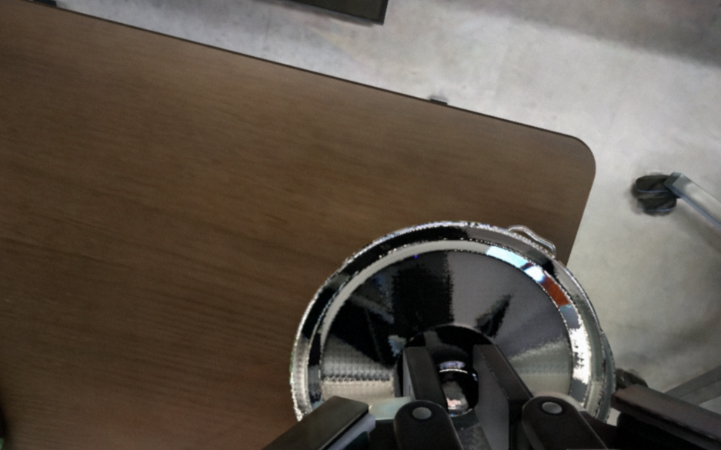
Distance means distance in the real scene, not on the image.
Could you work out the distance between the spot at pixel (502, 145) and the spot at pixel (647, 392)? 15.3 centimeters
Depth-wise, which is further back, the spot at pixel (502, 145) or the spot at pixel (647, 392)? the spot at pixel (502, 145)
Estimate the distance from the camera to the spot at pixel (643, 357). 101.6 centimeters
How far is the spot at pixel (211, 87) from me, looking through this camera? 24.5 centimeters
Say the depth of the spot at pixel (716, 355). 101.6 centimeters
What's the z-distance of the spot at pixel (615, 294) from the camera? 99.3 centimeters
